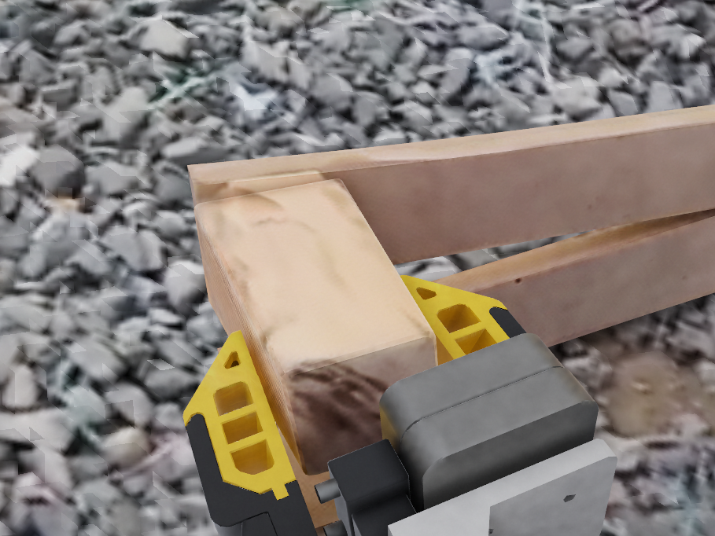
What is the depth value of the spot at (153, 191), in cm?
Close to 45.1 centimetres.
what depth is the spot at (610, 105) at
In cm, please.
Close to 49.0 centimetres.
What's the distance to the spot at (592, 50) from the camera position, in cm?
It's 50.7 centimetres away.
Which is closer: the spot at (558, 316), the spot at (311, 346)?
The spot at (311, 346) sits closer.
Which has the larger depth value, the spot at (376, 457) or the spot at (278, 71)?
Farther: the spot at (278, 71)
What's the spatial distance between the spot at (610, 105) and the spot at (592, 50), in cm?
roughly 4.0 centimetres
